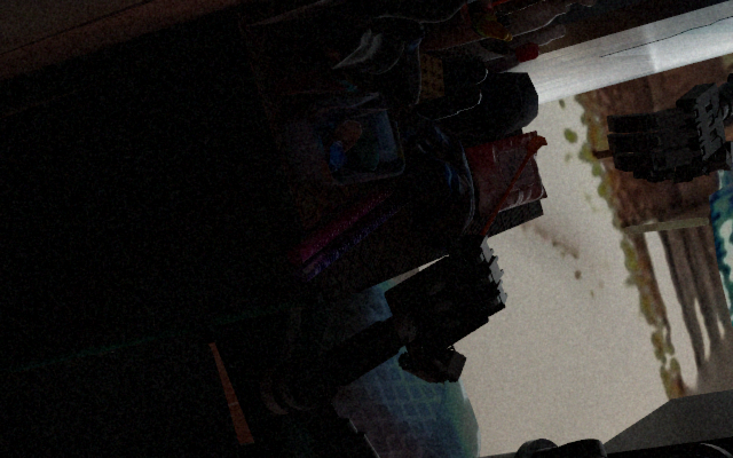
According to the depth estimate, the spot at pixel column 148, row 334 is 2.60 metres from the camera.
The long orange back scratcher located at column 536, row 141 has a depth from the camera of 2.74 metres.
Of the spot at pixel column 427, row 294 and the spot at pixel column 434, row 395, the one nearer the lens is the spot at pixel column 427, row 294.
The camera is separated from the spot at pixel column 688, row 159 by 2.83 metres.
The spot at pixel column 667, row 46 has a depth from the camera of 3.27 metres.
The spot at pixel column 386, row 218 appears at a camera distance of 2.50 metres.
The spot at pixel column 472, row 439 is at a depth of 3.39 metres.
